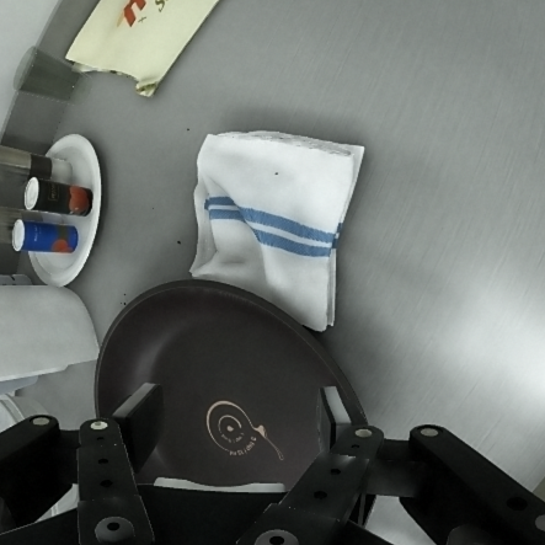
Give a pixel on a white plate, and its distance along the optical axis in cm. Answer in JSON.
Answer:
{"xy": [84, 154], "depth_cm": 44.2}

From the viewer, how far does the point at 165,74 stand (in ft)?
1.277

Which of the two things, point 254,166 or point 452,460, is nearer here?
point 452,460

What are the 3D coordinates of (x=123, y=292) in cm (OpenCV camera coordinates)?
(-18.2, 2.6, 41.9)

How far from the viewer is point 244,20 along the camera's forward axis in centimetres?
34.3

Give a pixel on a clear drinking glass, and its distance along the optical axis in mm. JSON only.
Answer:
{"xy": [76, 89], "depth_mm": 441}

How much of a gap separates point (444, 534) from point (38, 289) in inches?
20.18

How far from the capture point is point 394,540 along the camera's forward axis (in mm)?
273

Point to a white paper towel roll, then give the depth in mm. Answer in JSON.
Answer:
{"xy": [47, 324], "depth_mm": 386}

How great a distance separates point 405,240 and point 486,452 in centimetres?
19.4

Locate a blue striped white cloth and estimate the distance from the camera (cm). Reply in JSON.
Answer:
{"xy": [265, 249], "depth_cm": 27.5}

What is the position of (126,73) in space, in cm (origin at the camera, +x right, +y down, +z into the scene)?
(-20.3, -27.3, 41.9)

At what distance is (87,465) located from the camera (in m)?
0.066

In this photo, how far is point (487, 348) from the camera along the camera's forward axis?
0.246 m

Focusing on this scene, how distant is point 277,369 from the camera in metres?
0.323

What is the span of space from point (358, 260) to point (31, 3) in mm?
598

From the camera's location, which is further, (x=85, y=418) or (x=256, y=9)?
(x=85, y=418)

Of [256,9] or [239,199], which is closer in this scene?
[239,199]

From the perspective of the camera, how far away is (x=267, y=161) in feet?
0.949

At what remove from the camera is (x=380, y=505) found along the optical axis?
28.1 cm

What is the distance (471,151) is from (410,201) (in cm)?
6.7

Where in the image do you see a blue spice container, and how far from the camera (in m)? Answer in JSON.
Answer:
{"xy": [27, 239], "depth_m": 0.388}
